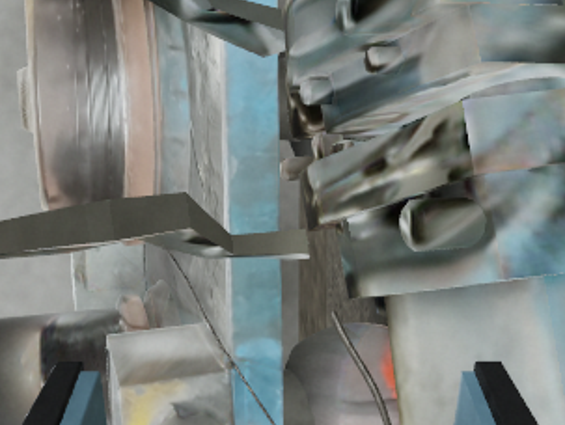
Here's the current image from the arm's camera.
Input: Is the surface at (x=409, y=302) further away from the camera than the surface at (x=239, y=358)?
Output: Nope.
Input: Find the depth of the surface at (x=258, y=176). [mm] Reply in plain English.
Output: I'd estimate 1088 mm.
Input: Checking: how far is the surface at (x=547, y=192) from my camera right now (mm)? Reply in plain English.
Output: Estimated at 207 mm.
Input: dist the surface at (x=409, y=302) to the surface at (x=388, y=77) (mm)? Reply in plain English.
Output: It's about 74 mm.
Input: Length of the straight line joining the surface at (x=547, y=192) and the surface at (x=258, y=176) (mm)? Reply in plain English.
Output: They're about 889 mm apart.
Input: Depth of the surface at (x=388, y=77) from the viewer (mm)? Reply in plain English.
Output: Roughly 232 mm from the viewpoint.
